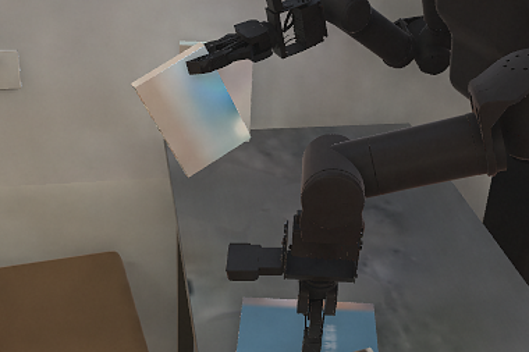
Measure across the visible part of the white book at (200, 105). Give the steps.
Real span ≈ 15.1 cm
Edge pixels: (158, 130), (226, 90)
Span in pixels = sqrt((226 - 158)^2 + (130 - 90)^2) = 79 px
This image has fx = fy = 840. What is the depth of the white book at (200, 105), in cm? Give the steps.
Distance from the camera = focal length * real span / span in pixels = 840 * 15.1 / 79 = 160.6 cm
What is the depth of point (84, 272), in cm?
188.5
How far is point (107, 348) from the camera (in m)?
1.676
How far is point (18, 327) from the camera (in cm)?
170.9
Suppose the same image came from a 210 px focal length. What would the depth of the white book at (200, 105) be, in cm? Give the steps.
Distance from the camera = focal length * real span / span in pixels = 210 * 15.1 / 79 = 40.1 cm
